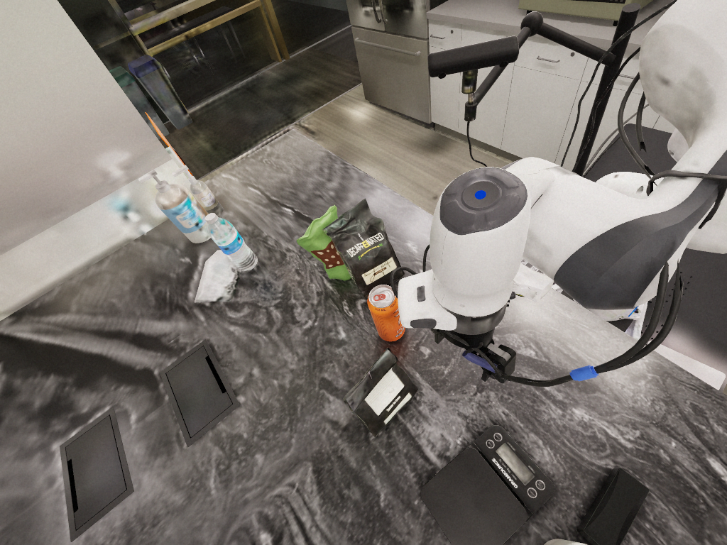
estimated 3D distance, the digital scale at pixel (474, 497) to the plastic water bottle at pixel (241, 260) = 78.8 cm
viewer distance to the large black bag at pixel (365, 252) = 77.9 cm
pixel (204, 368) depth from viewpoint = 81.7 cm
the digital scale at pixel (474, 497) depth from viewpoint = 54.3 cm
